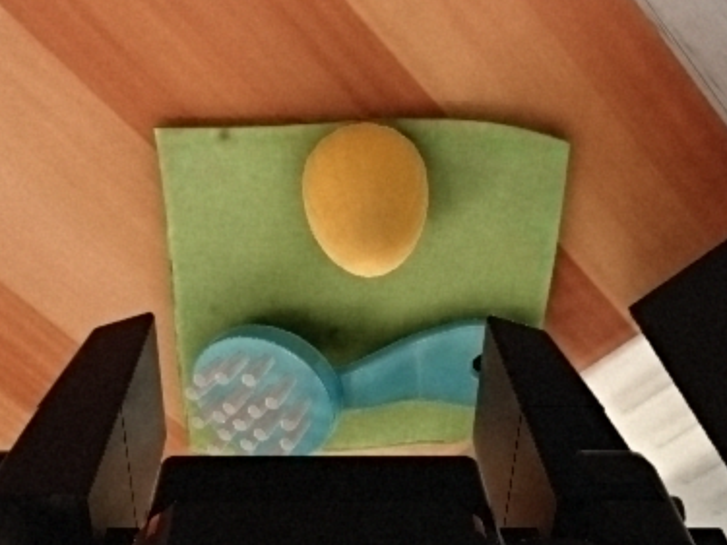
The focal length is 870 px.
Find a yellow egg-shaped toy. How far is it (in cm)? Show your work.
Location: (382, 177)
Edge pixels: (304, 200), (428, 200)
Size in pixels = 428 - 304 = 124 px
True size ≈ 3.0 cm
Distance = focal length * true size / size in pixels = 870 * 3.0 / 124 = 21.0 cm
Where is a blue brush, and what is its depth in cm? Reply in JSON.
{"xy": [293, 390], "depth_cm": 23.4}
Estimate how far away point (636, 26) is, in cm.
21.3
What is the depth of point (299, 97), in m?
0.22
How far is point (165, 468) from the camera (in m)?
0.07
